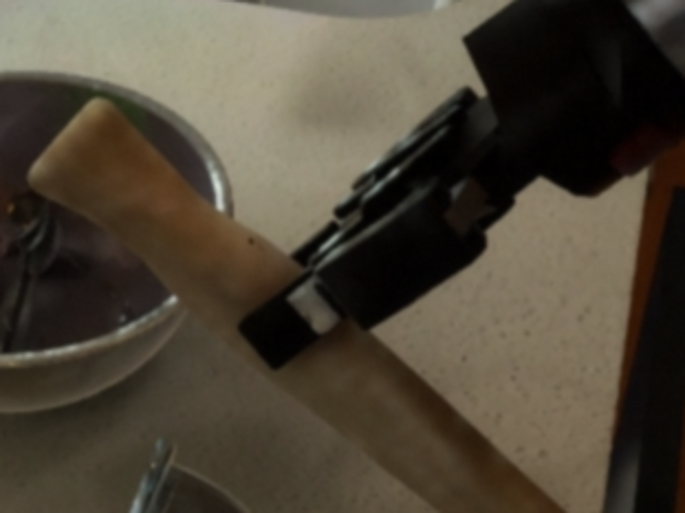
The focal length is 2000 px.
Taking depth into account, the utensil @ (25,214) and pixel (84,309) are 0.060m apart.
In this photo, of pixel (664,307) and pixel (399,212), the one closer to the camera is pixel (399,212).
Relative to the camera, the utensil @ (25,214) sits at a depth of 0.976m.
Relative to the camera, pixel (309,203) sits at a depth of 1.021m.
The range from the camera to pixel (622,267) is 1.000m.
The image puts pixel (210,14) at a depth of 1.135m.
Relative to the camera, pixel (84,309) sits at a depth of 0.953m.
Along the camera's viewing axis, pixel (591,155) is 0.663m out.
